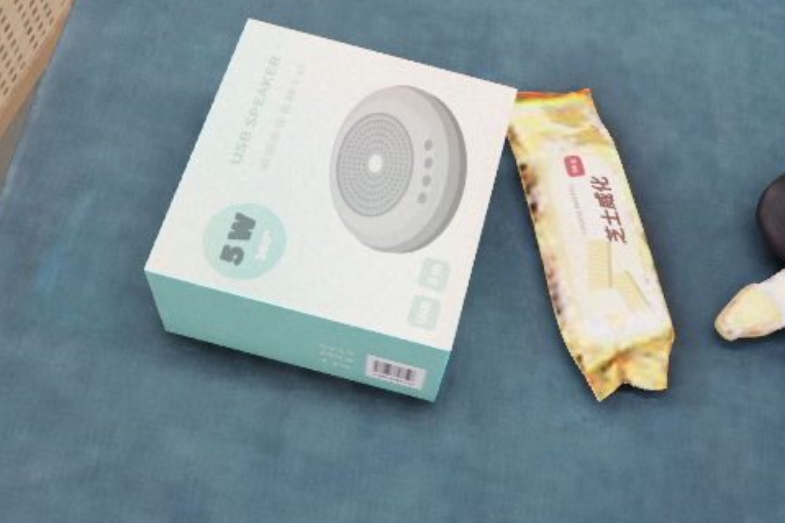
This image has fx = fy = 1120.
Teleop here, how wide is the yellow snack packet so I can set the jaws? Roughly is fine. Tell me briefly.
Around 0.07 meters across.
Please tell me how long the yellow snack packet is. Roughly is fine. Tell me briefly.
It's about 0.20 meters long.
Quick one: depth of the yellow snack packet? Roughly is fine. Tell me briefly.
I'd estimate 0.70 meters.
